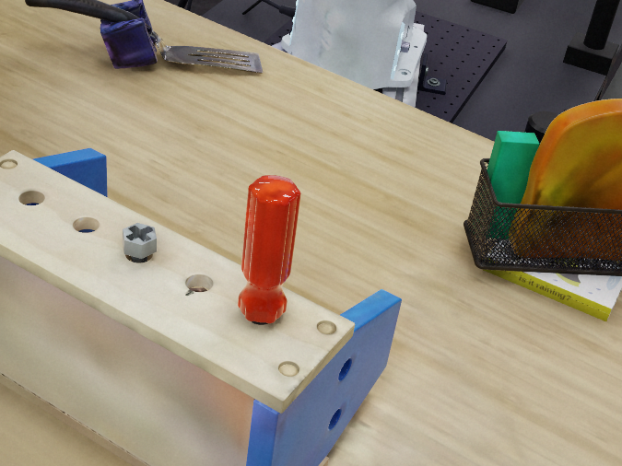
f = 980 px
how far away is the grey toy bolt at pixel x=142, y=236 from the camera in this shot
(A) 1744 mm
(B) 974 mm
(C) 544 mm
C
i need the depth for the red toy screwdriver at pixel x=266, y=298
(A) 316 mm
(B) 126 mm
(C) 500 mm
(D) 199 mm
C
What's the z-distance of the spot at pixel x=209, y=334 from the camera?
(A) 502 mm
(B) 295 mm
(C) 855 mm
(D) 1455 mm
A
At what distance from the camera does the spot at pixel x=389, y=161 appear?
(A) 582 mm
(B) 868 mm
(C) 1933 mm
(D) 1295 mm
B
